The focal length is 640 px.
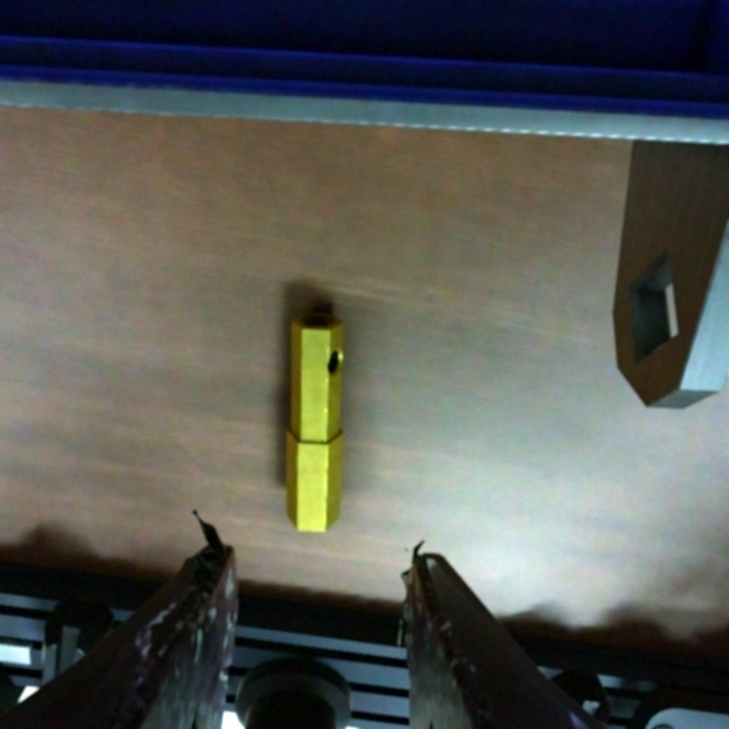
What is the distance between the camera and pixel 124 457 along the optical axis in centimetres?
26.6

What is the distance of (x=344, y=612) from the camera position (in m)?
0.301

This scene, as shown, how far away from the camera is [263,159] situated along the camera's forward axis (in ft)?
0.693

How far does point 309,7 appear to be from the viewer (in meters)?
0.079

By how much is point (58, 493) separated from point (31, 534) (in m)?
0.029

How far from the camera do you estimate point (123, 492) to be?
0.274m

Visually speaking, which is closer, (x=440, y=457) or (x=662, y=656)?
(x=440, y=457)

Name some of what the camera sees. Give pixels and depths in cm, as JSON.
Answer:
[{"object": "plug spanner", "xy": [316, 403], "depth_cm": 23.3}]

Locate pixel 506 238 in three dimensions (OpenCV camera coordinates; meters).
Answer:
(0.049, -0.043, 0.222)

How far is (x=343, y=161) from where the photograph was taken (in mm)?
211

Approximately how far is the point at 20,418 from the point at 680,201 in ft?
0.827

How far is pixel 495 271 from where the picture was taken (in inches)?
8.97

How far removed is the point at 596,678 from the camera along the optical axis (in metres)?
0.293

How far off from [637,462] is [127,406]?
20.7cm

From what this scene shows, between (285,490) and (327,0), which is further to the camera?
(285,490)

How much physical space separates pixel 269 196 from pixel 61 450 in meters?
0.138

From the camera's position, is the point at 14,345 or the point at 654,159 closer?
the point at 654,159

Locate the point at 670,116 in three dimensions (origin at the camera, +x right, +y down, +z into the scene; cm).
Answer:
(3.0, -2.4, 6.3)
